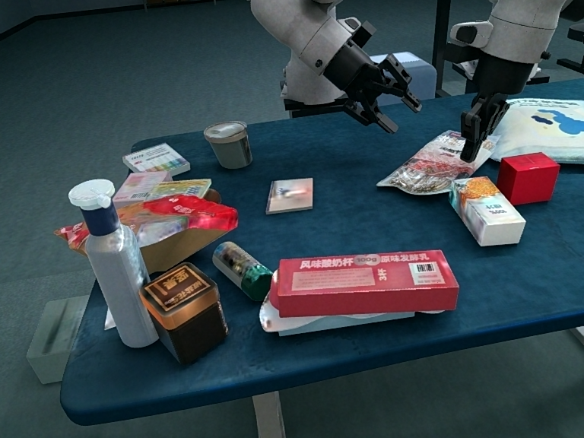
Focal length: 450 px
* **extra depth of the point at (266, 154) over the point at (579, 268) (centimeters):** 35
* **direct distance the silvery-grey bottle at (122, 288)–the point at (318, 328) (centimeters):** 22
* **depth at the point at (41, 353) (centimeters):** 134
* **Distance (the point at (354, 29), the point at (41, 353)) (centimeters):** 125
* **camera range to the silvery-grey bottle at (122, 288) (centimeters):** 46
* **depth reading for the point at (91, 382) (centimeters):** 48
